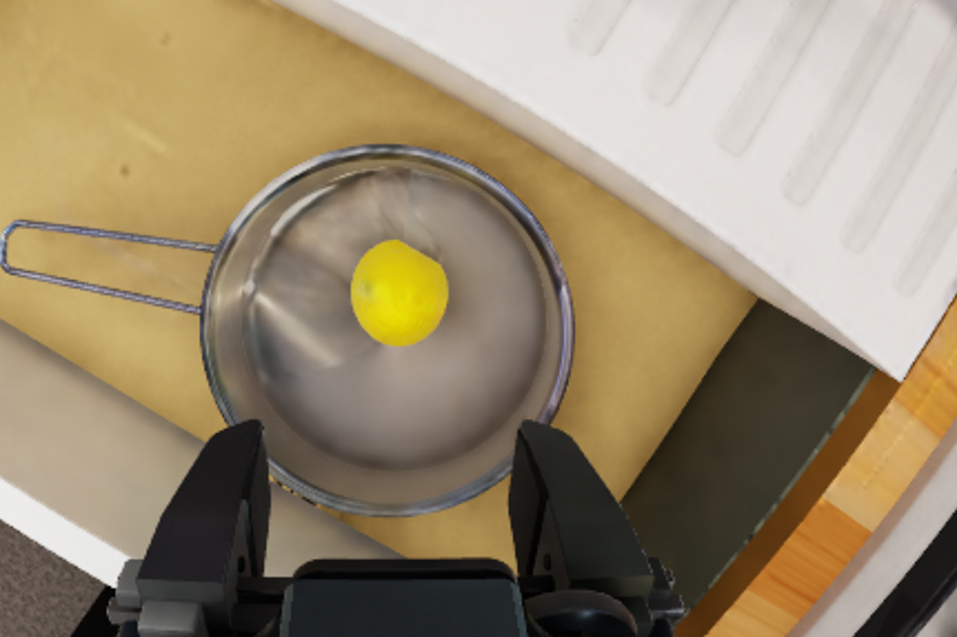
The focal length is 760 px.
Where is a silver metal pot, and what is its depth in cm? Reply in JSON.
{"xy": [400, 462], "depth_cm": 25.6}
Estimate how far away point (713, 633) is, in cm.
17.3
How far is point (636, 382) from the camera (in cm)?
24.6
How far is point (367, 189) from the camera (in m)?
0.237
